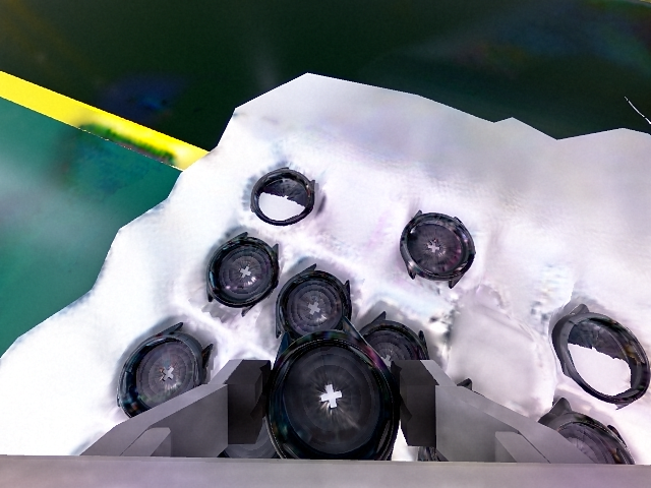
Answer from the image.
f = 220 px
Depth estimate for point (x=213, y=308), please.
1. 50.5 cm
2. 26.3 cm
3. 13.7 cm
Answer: 3
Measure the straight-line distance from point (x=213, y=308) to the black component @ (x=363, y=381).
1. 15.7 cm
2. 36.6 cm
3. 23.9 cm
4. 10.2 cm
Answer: 4
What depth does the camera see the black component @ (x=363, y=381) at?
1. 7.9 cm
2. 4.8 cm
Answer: 1
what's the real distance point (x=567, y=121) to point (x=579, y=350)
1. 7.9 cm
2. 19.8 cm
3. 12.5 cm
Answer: 2
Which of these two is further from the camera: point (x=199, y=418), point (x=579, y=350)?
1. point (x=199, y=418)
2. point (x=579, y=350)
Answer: 2
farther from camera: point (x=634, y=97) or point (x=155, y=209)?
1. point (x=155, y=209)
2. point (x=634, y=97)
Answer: 2
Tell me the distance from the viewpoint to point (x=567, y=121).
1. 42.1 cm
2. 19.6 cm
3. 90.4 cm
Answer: 2
